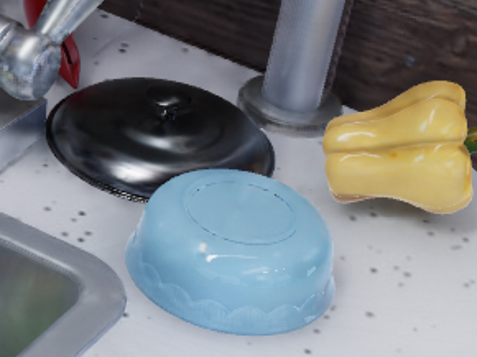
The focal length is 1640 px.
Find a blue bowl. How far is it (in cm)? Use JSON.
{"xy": [239, 283], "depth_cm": 56.2}
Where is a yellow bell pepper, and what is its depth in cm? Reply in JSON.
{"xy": [436, 153], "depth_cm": 61.5}
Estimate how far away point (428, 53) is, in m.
0.68
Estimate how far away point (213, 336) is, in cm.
56.7
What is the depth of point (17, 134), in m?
0.64
